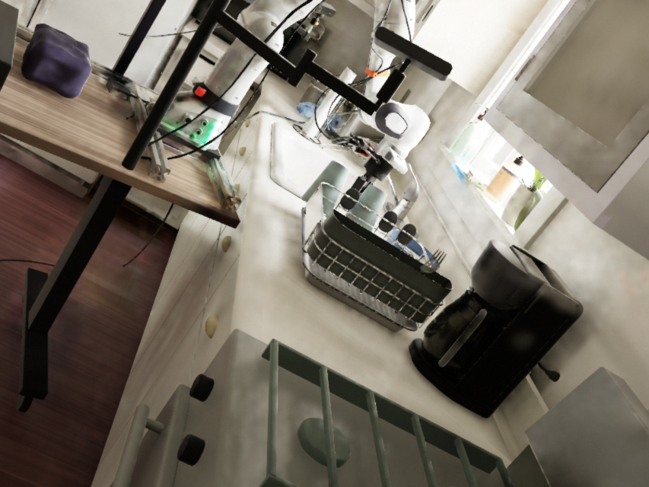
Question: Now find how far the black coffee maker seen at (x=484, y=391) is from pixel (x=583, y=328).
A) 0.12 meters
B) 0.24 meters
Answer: B

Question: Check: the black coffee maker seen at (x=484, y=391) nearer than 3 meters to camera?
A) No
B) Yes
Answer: B

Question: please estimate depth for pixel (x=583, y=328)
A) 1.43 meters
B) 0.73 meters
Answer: A

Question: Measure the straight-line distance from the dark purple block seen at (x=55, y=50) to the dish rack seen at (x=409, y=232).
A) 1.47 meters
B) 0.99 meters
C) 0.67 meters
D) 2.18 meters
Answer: B

